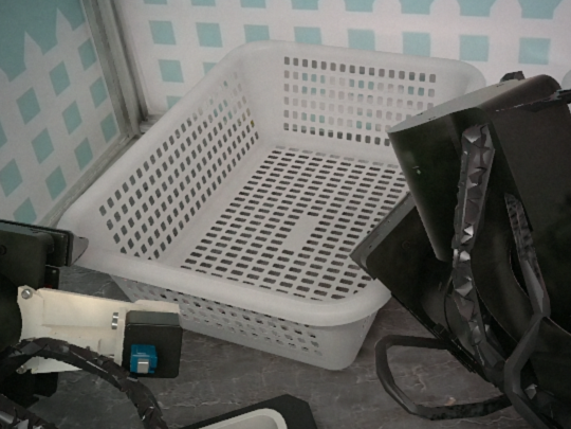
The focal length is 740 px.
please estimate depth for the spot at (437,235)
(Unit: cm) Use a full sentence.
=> The range from the camera to the spot at (437,235) is 30.0 cm.
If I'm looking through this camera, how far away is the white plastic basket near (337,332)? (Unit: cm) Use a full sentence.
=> Looking through the camera, the white plastic basket near (337,332) is about 51.1 cm away.
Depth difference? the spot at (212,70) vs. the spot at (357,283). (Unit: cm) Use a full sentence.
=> The range offset of the spot at (212,70) beyond the spot at (357,283) is 11.5 cm.
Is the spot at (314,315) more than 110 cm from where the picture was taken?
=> No.
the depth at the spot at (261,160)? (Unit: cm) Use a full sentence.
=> The camera depth at the spot at (261,160) is 78.3 cm.
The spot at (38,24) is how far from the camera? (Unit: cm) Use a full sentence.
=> In camera coordinates, the spot at (38,24) has a depth of 77.5 cm.
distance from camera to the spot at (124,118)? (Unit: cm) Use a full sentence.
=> Measured from the camera, the spot at (124,118) is 93.6 cm away.
